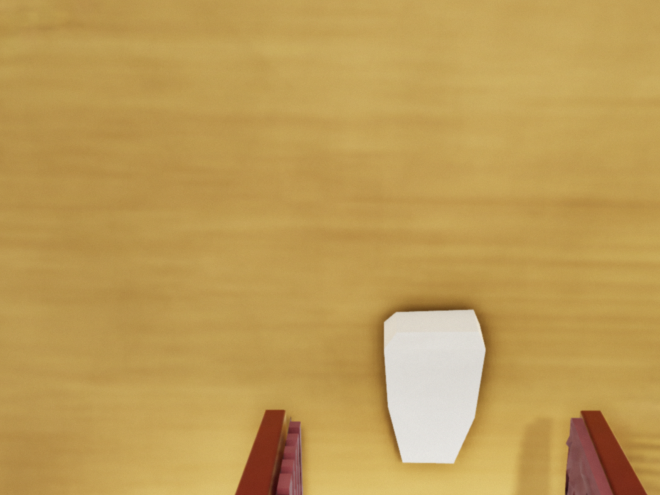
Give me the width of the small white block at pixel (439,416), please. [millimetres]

20 mm

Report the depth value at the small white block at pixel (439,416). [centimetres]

18.5 cm

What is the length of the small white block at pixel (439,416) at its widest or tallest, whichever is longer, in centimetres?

3.3 cm

